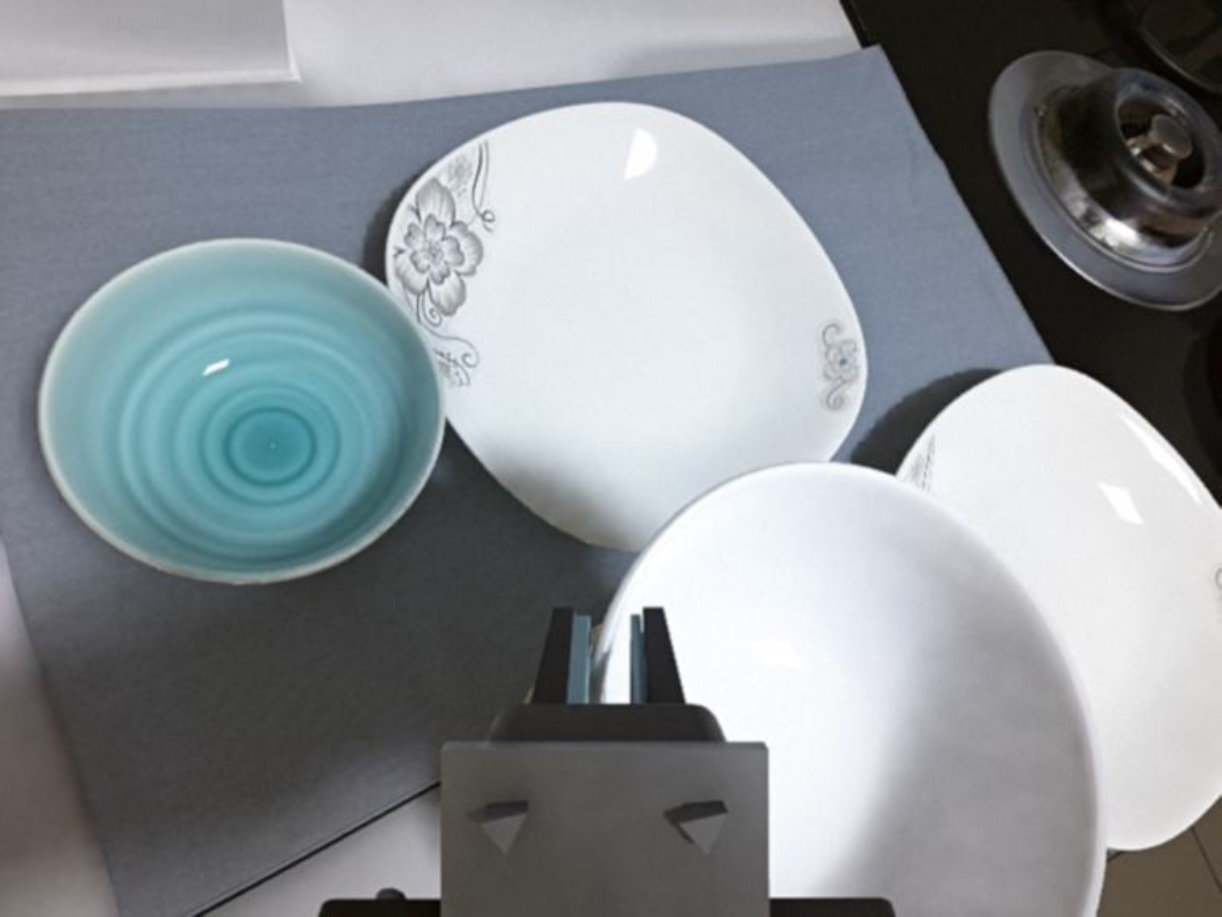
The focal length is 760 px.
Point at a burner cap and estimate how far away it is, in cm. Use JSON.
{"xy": [1167, 131], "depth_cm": 48.0}
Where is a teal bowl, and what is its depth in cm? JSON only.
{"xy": [199, 444], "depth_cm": 28.1}
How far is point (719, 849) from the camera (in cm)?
6.2
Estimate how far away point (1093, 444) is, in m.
0.406
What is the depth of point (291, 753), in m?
0.267
